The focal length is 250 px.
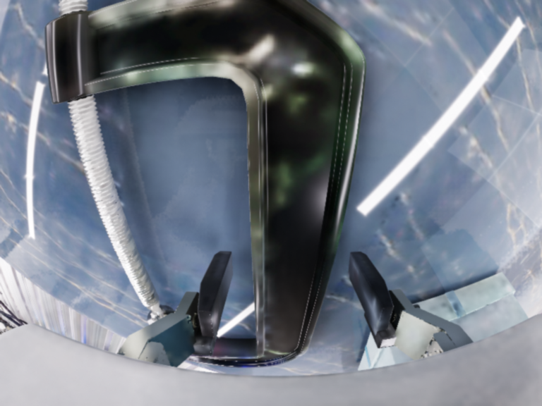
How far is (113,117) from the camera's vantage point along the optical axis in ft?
0.348

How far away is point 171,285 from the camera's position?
0.571 feet

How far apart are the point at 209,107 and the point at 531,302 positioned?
551 mm

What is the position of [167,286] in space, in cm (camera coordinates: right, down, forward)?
(-8.0, 6.4, 17.5)

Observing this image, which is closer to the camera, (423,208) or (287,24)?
(287,24)

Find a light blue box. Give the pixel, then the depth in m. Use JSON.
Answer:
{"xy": [480, 297], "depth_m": 0.162}

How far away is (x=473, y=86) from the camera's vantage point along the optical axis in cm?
9.3

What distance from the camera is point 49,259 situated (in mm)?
169

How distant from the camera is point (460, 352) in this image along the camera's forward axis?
46mm

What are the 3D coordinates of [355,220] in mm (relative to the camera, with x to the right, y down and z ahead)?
(49, 10, 140)

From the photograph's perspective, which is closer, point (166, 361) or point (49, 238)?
point (166, 361)

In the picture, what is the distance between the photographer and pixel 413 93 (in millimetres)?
99

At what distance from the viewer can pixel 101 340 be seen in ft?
0.859

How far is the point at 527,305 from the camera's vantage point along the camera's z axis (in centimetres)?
24.5

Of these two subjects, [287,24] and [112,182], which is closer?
[287,24]

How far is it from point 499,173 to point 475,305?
4.77 inches

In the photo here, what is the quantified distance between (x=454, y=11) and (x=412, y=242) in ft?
0.469

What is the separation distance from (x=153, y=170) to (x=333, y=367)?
307mm
